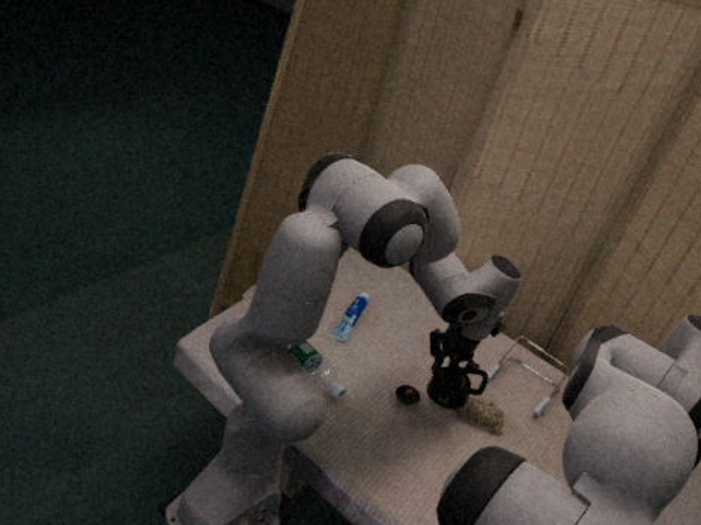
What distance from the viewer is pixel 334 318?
1.75 metres

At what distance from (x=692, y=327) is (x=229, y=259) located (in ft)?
5.04

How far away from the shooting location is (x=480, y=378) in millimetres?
1675

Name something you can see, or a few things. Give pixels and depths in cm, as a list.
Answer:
- dark green teapot (455, 391): 142.7 cm

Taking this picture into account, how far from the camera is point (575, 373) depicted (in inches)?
29.33

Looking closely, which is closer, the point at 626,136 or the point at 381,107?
the point at 626,136

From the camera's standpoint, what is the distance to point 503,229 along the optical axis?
1871 mm

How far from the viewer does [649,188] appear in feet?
5.47

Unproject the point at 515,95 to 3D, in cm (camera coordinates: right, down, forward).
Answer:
(42.1, -42.7, 167.9)

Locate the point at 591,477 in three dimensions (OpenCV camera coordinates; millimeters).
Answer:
(208, 185, 557)

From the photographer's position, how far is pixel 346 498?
132.4 cm

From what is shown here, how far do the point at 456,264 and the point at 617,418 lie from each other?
72.0 cm

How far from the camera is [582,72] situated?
5.261 feet

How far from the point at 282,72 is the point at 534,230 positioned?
0.84 meters

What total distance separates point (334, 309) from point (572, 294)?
0.70 meters

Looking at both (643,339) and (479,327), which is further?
(643,339)

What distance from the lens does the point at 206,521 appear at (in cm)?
112.0

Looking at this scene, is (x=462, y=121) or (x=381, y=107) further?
(x=381, y=107)
